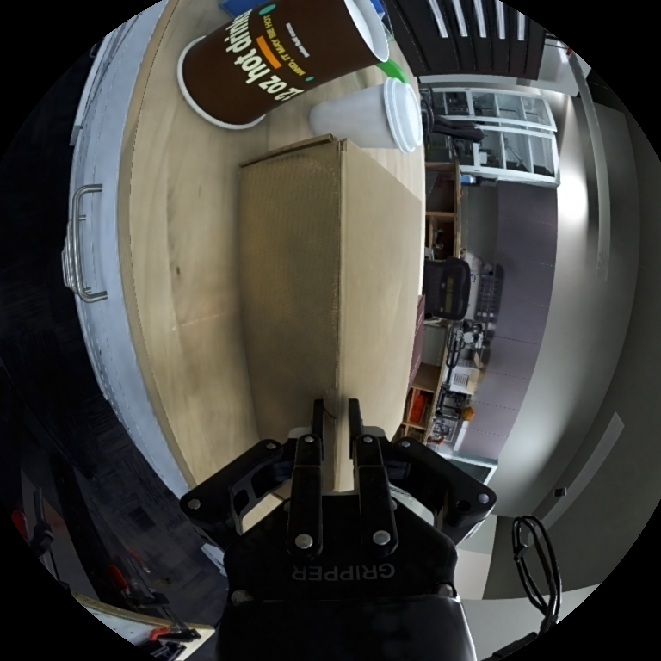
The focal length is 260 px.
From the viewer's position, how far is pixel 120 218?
0.105 meters

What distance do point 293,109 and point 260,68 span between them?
0.379ft

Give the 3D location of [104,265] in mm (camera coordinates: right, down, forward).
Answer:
(-200, -58, 159)

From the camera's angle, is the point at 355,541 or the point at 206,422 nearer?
the point at 355,541

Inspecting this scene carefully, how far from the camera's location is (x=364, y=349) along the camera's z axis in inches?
7.01

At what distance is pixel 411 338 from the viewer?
0.318 m

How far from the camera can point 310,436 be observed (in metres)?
0.121

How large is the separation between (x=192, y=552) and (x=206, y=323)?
1863 mm

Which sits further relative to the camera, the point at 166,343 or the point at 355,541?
the point at 166,343

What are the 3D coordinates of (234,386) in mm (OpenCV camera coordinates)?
(-75, 44, 187)

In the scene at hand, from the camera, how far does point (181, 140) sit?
105 mm

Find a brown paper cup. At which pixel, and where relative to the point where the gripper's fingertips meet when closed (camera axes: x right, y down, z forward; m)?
(229,68), offset (-0.058, -0.196, -0.087)

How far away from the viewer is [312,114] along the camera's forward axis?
19.1 centimetres

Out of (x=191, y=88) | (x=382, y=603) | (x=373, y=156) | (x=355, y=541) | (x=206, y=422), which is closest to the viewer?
(x=382, y=603)

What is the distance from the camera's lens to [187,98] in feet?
0.302

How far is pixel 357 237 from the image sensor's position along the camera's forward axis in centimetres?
14.1

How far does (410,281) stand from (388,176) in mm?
122

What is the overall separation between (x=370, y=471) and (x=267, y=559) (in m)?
0.054
